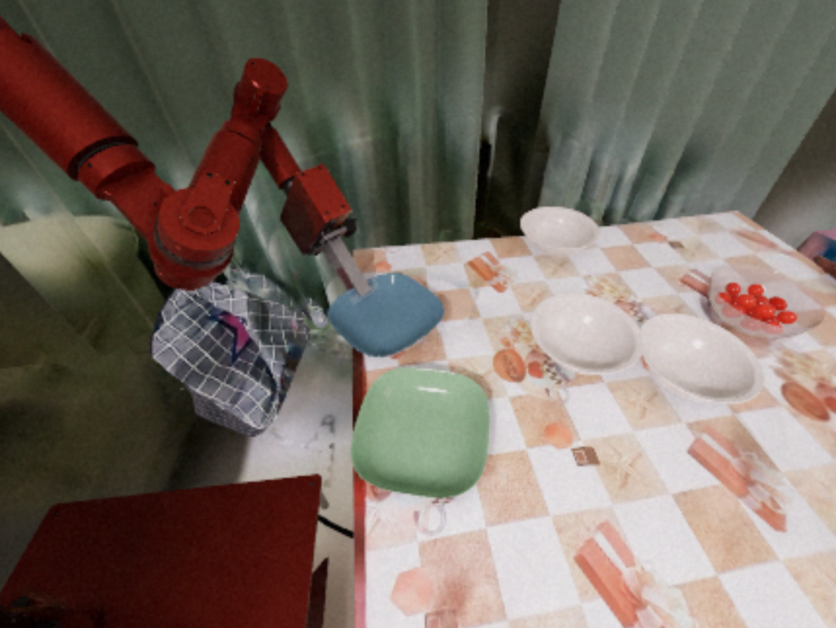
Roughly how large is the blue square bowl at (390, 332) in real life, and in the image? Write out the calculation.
True size ~ 14.5 cm
Edges: (345, 341), (424, 288)
Size in the image = sqrt((424 - 345)**2 + (341 - 288)**2) = 95 px
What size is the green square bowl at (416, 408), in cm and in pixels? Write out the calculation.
True size ~ 14.6 cm
Edges: (356, 422), (488, 441)
Size in the image = sqrt((488 - 356)**2 + (441 - 422)**2) = 133 px
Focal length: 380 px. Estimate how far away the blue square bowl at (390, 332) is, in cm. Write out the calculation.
Depth = focal length * true size / size in the image = 380 * 14.5 / 95 = 58.0 cm
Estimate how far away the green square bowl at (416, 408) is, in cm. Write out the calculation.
Depth = focal length * true size / size in the image = 380 * 14.6 / 133 = 41.7 cm
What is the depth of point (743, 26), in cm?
88.0
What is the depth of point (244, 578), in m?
0.703
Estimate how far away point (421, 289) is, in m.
0.581
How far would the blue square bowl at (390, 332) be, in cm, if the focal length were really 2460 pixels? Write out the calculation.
Depth = focal length * true size / size in the image = 2460 * 14.5 / 95 = 375.5 cm
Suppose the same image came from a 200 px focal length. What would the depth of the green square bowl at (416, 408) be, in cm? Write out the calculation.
Depth = focal length * true size / size in the image = 200 * 14.6 / 133 = 22.0 cm
